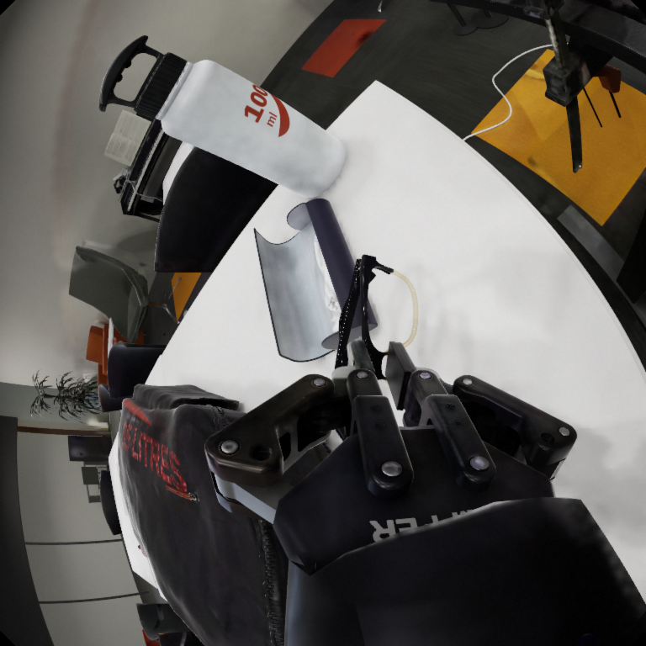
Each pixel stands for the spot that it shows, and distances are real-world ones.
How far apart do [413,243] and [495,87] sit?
4.030 ft

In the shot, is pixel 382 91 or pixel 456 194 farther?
pixel 382 91

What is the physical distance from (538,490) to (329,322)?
0.883 ft

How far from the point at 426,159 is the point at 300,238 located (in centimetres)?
18.1

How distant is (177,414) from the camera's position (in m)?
0.283

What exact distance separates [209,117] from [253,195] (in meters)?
0.568

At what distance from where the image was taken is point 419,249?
261 mm

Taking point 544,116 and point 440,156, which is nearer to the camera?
point 440,156

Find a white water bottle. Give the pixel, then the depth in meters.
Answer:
(229, 117), 0.235 meters

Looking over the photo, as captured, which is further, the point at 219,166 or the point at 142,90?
the point at 219,166

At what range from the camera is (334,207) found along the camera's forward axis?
0.343m

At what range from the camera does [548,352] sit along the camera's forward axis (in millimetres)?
176

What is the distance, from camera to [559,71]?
0.429 feet

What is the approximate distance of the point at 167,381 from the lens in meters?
0.664

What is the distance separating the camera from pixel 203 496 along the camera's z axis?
0.790 ft

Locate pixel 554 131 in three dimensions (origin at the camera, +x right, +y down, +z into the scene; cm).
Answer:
(79.8, -65.9, 69.8)

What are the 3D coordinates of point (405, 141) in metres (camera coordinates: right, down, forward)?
(0.089, -0.194, 0.282)

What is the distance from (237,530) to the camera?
0.200 metres
